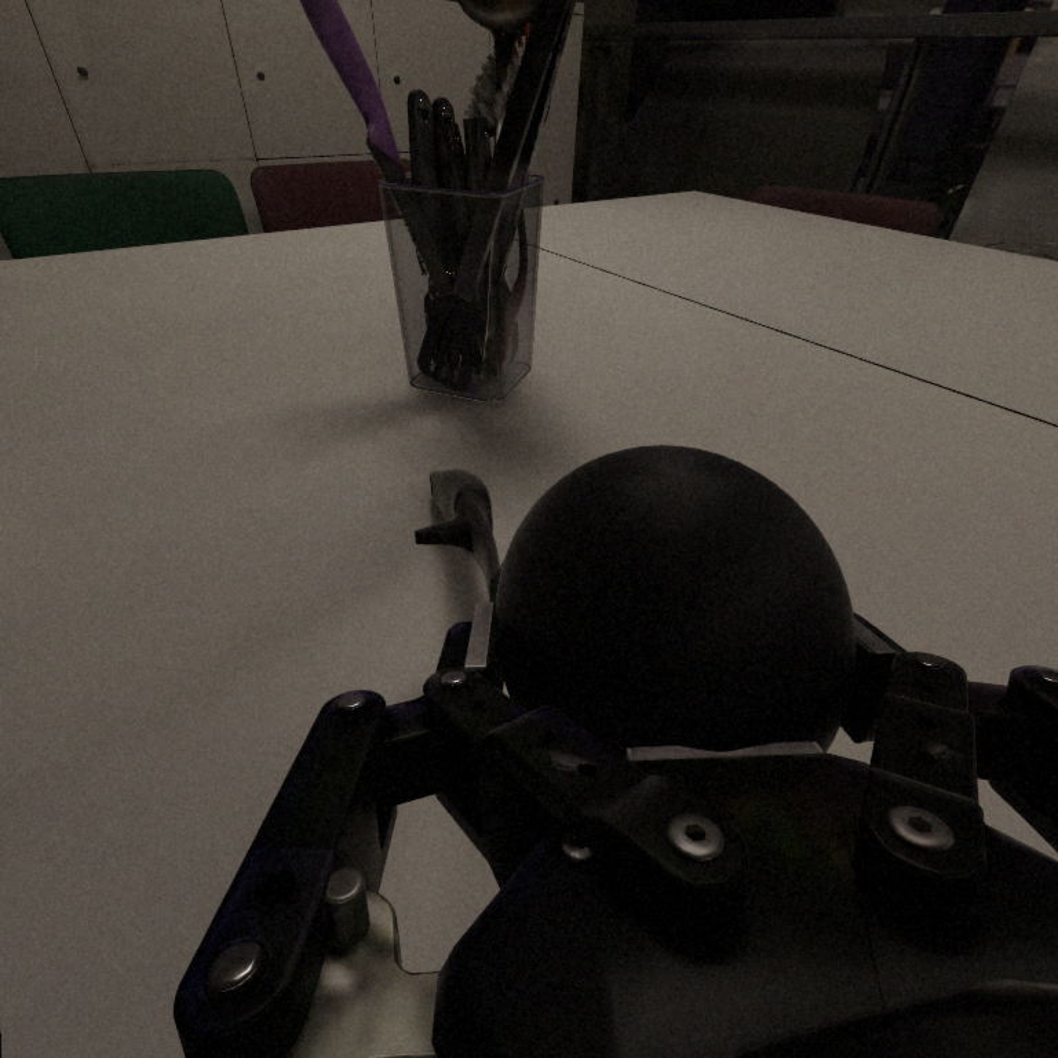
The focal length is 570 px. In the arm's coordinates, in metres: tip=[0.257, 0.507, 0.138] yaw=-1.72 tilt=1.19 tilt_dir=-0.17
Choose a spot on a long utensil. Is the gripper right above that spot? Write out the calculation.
Long utensil: at (524, 124)
Spot straight below the gripper: (598, 796)
Gap right in the image ≈ -0.029 m
Gap up in the image ≈ 0.357 m
Image right, in the arm's axes = (cos(yaw), sin(yaw)) = (cos(-1.72), sin(-1.72)) = (-0.149, -0.989)
Image up, in the arm's axes = (-sin(yaw), cos(yaw)) = (0.989, -0.149)
Move = gap right · image right + gap up · image up = -0.029 · (-0.149, -0.989) + 0.357 · (0.989, -0.149) = (0.357, -0.025) m
Goal = tip + move = (0.257, 0.507) + (0.357, -0.025) = (0.614, 0.482) m
Distance to move = √(0.357² + (-0.025)²) = 0.358 m
Lined up (within 0.02 m)? 0.358 ≥ 0.02, so no
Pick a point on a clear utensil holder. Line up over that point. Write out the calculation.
Clear utensil holder: at (471, 241)
Spot straight below the gripper: (598, 796)
Gap right in the image ≈ -0.067 m
Gap up in the image ≈ 0.351 m
Image right, in the arm's axes = (cos(yaw), sin(yaw)) = (cos(-1.72), sin(-1.72)) = (-0.149, -0.989)
Image up, in the arm's axes = (-sin(yaw), cos(yaw)) = (0.989, -0.149)
Move = gap right · image right + gap up · image up = -0.067 · (-0.149, -0.989) + 0.351 · (0.989, -0.149) = (0.357, 0.014) m
Goal = tip + move = (0.257, 0.507) + (0.357, 0.014) = (0.614, 0.521) m
Distance to move = √(0.357² + 0.014²) = 0.357 m
Lined up before moving (within 0.02 m)? 0.357 ≥ 0.02, so no
